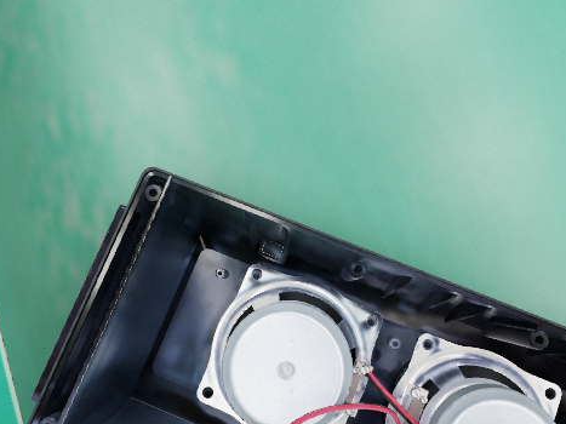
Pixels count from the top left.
the silver speaker driver @ (291, 351) distance to camera: 148 mm
the spot at pixel (544, 387) range from camera: 169 mm
the spot at pixel (313, 118) distance from lens: 214 mm
3D distance between the spot at pixel (432, 299) and the silver speaker driver @ (291, 351): 59 mm
the spot at pixel (450, 86) z distance from camera: 212 mm
range to the spot at pixel (331, 53): 219 mm
the spot at pixel (331, 53) distance from the spot at pixel (544, 387): 180 mm
Distance (the spot at pixel (450, 86), the spot at pixel (456, 187)): 51 mm
